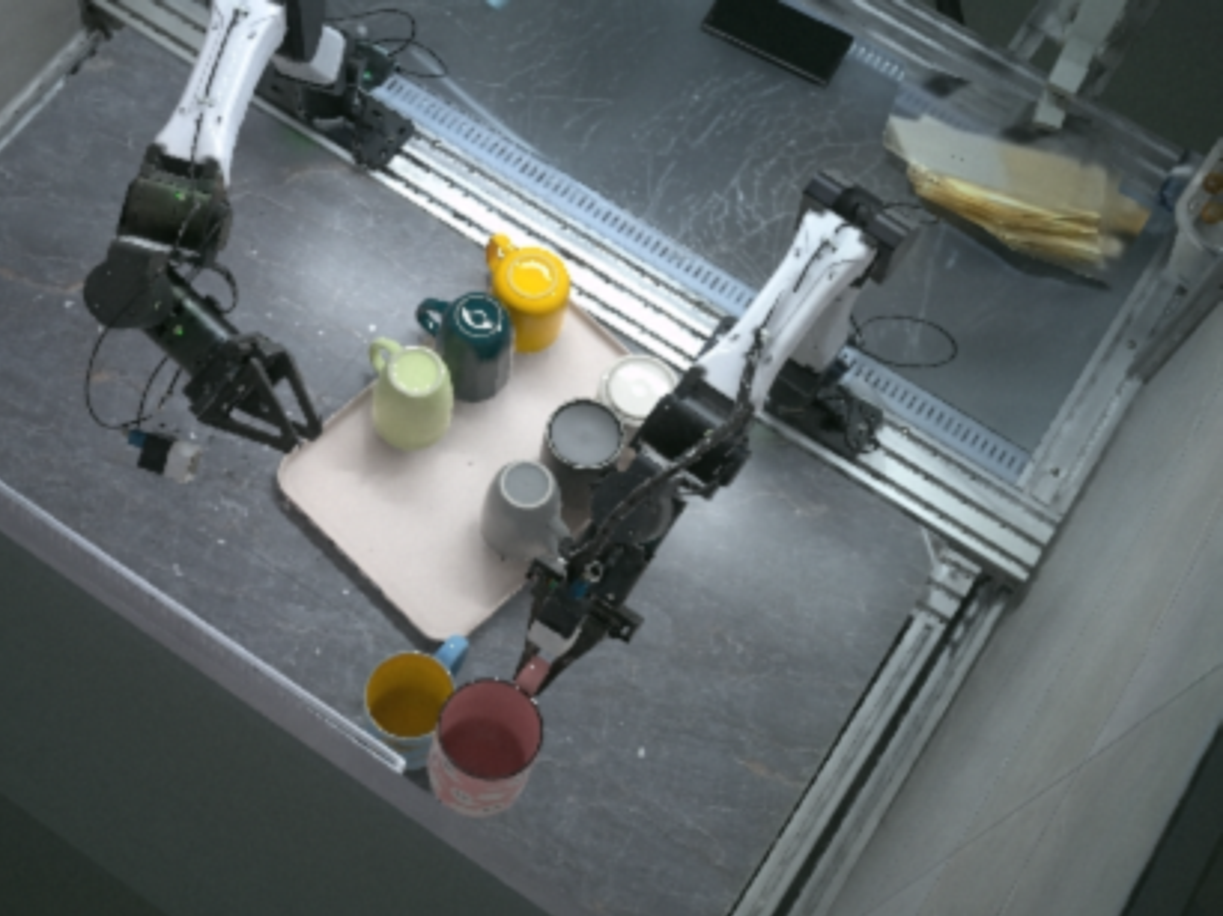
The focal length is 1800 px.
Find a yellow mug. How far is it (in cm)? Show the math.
Location: (532, 308)
Edges: (527, 248), (527, 355)
Size in the image = 355 − 248 = 107 px
Physical size ≈ 11.9 cm
Distance from the camera = focal length × physical size / size in the image = 1800 × 11.9 / 107 = 200.2 cm
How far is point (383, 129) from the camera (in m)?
2.03
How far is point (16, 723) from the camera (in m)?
1.31
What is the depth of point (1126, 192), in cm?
205.6
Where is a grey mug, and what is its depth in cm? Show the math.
Location: (520, 487)
Edges: (480, 510), (560, 510)
Size in the image = 560 − 480 = 80 px
Physical size ≈ 8.0 cm
Distance from the camera = focal length × physical size / size in the image = 1800 × 8.0 / 80 = 180.0 cm
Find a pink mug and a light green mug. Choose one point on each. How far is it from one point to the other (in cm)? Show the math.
Pink mug: at (505, 741), depth ≈ 156.8 cm
Light green mug: at (407, 407), depth ≈ 179.8 cm
Offset in the image plane ≈ 31.4 cm
Depth offset = 179.8 − 156.8 = 23.0 cm
Straight-line distance = √(offset in the image plane² + depth offset²) = √(31.4² + 23.0²) = 38.9 cm
